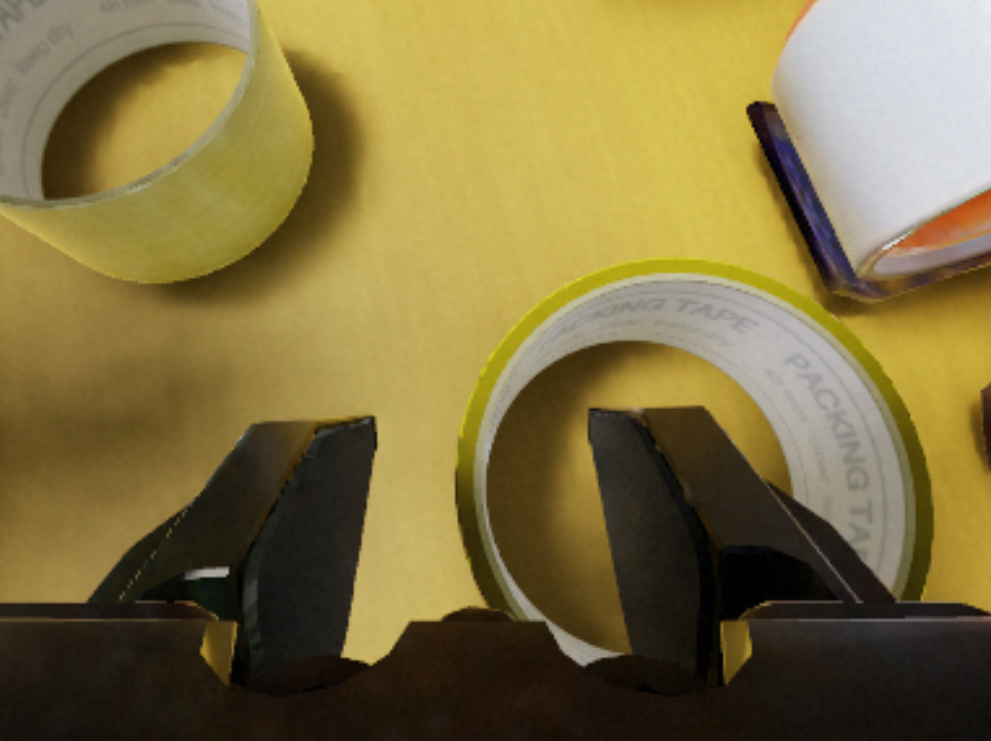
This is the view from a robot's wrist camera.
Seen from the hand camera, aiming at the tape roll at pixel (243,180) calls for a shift up.
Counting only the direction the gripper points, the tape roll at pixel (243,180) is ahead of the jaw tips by 3 inches.
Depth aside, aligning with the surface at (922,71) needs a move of 3 inches right and 2 inches up.
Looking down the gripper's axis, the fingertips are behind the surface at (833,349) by 1 inch.
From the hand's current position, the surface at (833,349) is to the right.
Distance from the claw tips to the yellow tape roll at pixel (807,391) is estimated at 3 inches.
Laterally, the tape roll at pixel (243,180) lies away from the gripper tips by 2 inches left.
